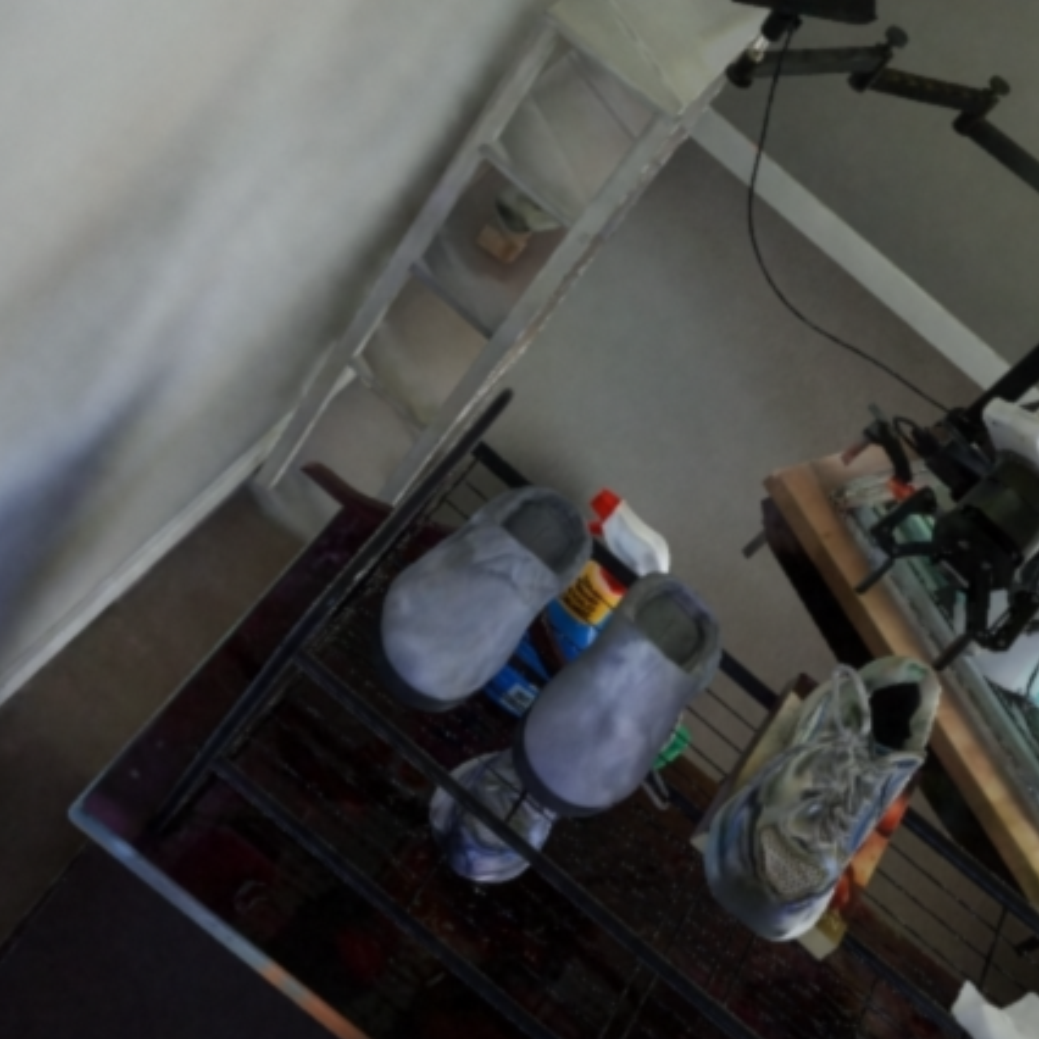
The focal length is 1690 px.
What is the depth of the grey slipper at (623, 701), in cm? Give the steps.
True size ~ 9.1 cm
Edge pixels: (574, 658), (665, 738)
Size in pixels = sqrt((665 - 574)**2 + (738 - 658)**2) = 121 px
Depth = focal length * true size / size in pixels = 1690 * 9.1 / 121 = 127.1 cm
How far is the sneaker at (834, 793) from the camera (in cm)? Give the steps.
True size ~ 8.8 cm
Edge pixels: (778, 755), (877, 822)
Size in pixels = sqrt((877 - 778)**2 + (822 - 755)**2) = 120 px
Depth = focal length * true size / size in pixels = 1690 * 8.8 / 120 = 123.9 cm
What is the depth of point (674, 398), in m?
3.358
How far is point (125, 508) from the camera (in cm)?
214.5
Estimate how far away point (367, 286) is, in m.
2.489
